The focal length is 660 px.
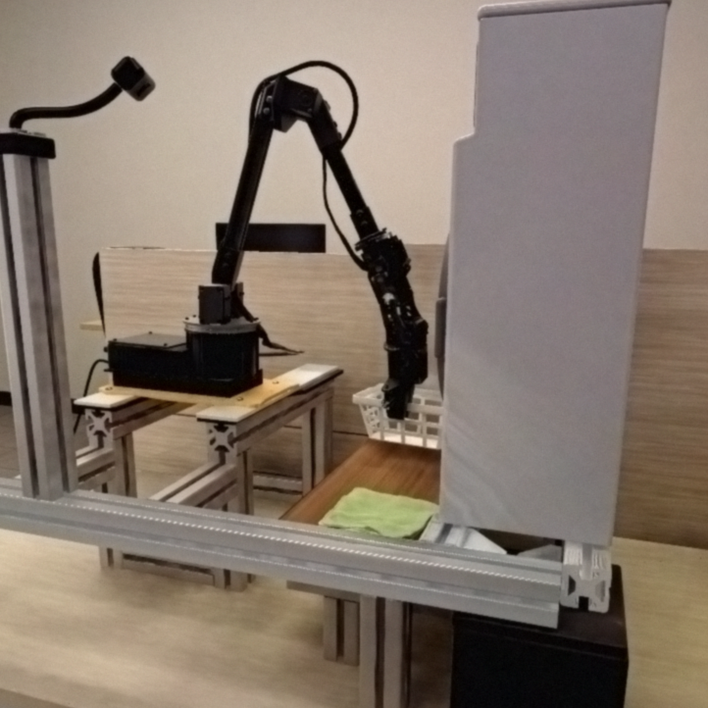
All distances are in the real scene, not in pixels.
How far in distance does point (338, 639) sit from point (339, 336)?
503 mm

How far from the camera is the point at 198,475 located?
753 mm

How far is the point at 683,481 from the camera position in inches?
36.44

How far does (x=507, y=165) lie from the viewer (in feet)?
1.796

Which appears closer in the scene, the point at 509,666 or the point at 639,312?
the point at 509,666

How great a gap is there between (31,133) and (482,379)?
47.4cm

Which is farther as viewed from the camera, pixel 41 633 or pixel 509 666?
pixel 41 633

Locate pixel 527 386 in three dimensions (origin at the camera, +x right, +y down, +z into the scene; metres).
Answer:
(0.151, 0.029, 0.572)

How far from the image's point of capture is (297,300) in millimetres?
1082

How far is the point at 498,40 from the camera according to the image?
1.752ft

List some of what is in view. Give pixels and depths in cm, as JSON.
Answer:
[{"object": "washing machine", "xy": [585, 121], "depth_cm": 52.2}, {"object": "white basket", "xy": [368, 393], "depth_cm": 97.4}]

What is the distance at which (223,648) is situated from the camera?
0.707 m

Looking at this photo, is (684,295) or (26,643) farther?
(684,295)

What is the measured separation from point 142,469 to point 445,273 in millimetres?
814

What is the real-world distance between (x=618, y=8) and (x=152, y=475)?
1037 mm

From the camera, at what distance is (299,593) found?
81.7 cm

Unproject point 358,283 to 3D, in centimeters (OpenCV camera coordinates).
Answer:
(0.7, -10.9, 104.2)

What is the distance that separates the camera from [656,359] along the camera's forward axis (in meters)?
0.912
